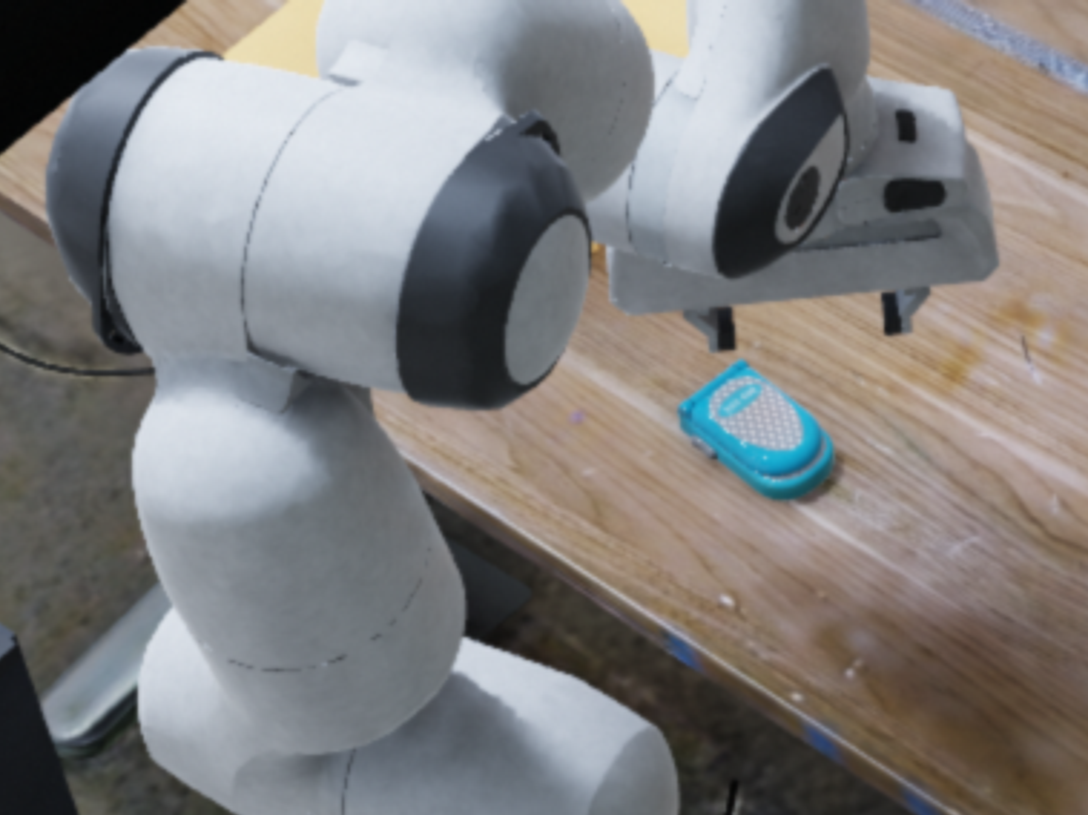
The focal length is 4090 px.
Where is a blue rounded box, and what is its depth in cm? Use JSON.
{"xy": [716, 423], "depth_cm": 232.7}
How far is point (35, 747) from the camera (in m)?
2.389
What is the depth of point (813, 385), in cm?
237.3
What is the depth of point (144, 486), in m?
1.574
